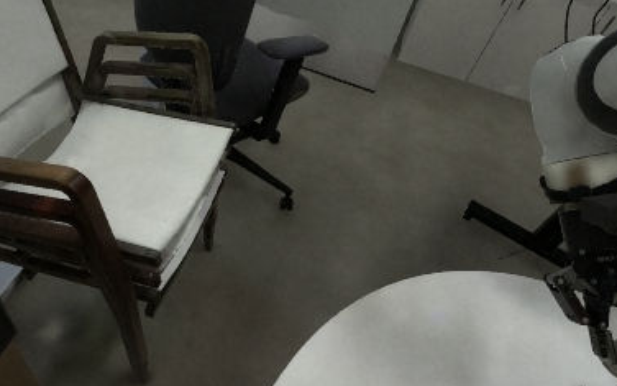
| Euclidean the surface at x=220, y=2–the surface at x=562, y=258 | 1588 mm |
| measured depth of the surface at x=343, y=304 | 1510 mm |
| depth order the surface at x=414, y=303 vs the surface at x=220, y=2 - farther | the surface at x=220, y=2 |
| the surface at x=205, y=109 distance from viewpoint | 1062 mm |
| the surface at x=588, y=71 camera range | 414 mm |
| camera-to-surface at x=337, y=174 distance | 1963 mm |
